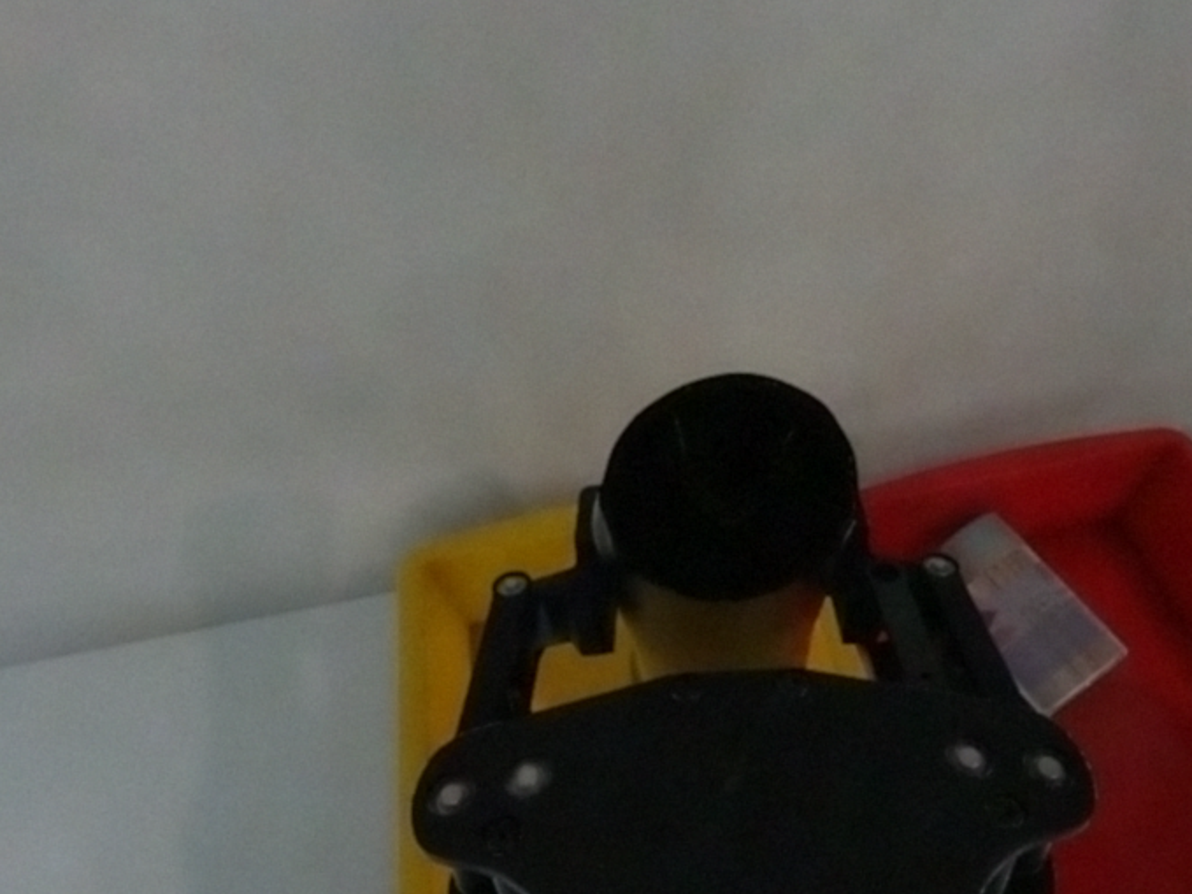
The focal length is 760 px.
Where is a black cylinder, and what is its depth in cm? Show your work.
Location: (694, 510)
Opposite edges: (595, 538), (858, 509)
Apparent span = √((858 − 595)² + (538 − 509)²) = 265 px
Physical span ≈ 4.5 cm
Distance from the camera = focal length × physical span ÷ apparent span = 760 × 4.5 ÷ 265 = 12.9 cm
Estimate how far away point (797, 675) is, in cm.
11.5
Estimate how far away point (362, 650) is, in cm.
38.2
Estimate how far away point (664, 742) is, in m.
0.11
